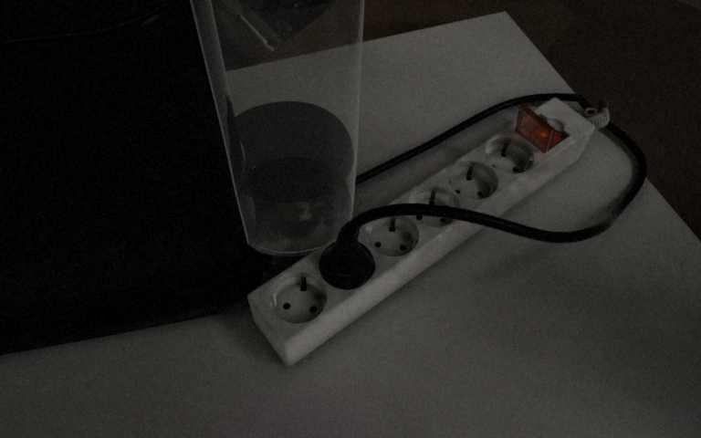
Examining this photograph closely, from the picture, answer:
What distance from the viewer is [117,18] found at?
0.222 metres

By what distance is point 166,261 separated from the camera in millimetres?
366

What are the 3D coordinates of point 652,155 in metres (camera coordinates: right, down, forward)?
(0.827, -0.174, 1.506)

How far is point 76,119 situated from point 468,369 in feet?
0.961

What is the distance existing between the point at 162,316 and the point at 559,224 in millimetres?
326

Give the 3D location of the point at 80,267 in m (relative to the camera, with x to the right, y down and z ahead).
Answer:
(-0.173, 0.031, 0.352)

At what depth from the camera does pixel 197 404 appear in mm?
371

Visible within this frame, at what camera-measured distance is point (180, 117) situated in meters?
0.278

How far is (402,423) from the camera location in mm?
367

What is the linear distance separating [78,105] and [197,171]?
0.250 ft

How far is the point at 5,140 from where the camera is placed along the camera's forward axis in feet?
0.843

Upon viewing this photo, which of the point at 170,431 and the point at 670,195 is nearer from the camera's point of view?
the point at 170,431

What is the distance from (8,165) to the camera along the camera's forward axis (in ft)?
0.886

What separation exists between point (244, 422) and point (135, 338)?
103mm

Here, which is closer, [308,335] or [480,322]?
[308,335]

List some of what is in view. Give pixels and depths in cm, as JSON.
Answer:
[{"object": "clear cylinder", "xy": [282, 157], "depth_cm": 31.6}, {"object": "white power strip", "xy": [326, 310], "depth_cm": 36.6}, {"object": "black power cable", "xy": [470, 216], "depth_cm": 32.1}]

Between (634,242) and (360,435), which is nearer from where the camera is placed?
(360,435)

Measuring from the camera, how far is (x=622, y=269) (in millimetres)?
438
